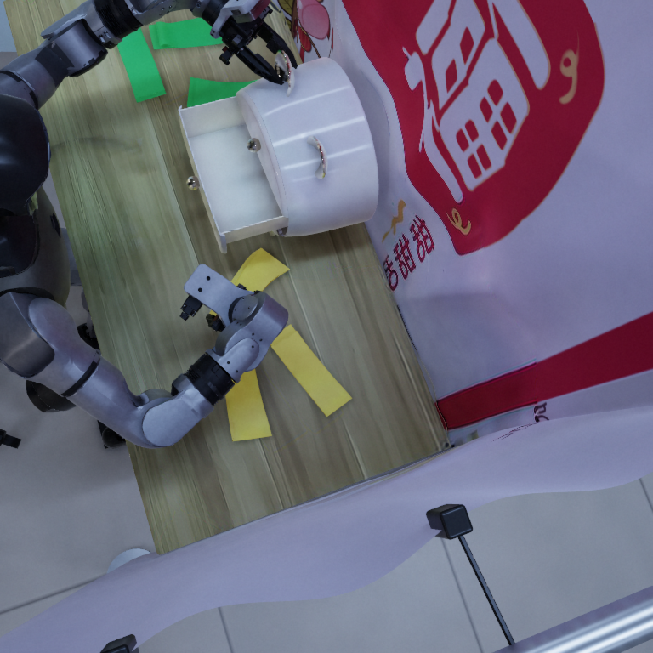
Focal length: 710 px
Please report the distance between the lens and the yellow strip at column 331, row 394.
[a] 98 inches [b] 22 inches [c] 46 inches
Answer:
c
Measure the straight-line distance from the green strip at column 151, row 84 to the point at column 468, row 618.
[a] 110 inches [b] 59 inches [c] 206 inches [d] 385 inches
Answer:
b
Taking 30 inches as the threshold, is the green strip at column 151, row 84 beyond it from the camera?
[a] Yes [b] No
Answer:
a
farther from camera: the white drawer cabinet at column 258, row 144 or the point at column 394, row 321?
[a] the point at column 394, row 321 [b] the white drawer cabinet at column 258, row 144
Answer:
a
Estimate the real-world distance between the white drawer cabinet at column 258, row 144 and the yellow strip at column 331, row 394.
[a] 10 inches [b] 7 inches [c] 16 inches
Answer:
c
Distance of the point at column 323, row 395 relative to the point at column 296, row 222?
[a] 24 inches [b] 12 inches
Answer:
b
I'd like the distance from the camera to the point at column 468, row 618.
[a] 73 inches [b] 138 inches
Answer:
a
